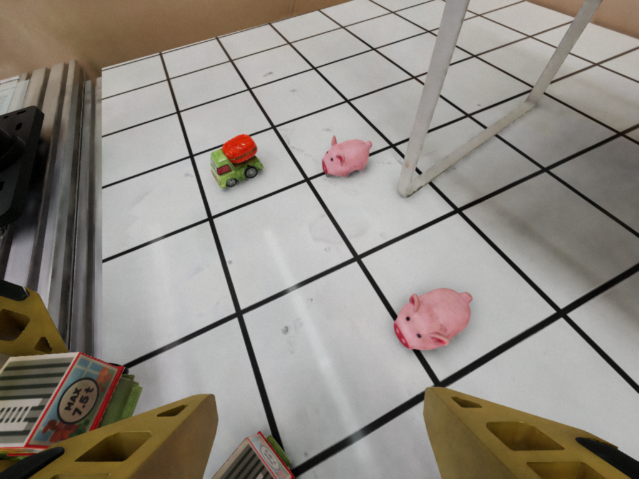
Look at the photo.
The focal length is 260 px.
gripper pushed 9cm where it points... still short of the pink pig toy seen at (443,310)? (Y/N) N
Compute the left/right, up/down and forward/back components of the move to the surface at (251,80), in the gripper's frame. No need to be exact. Left: 10cm; up: 20cm; forward: 35cm
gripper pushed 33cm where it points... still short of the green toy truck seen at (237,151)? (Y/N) N
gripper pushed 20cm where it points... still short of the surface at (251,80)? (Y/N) Y
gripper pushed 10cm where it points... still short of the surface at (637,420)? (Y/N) N
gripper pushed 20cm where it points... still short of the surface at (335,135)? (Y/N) Y
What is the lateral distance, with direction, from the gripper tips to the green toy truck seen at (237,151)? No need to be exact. Left: 8cm
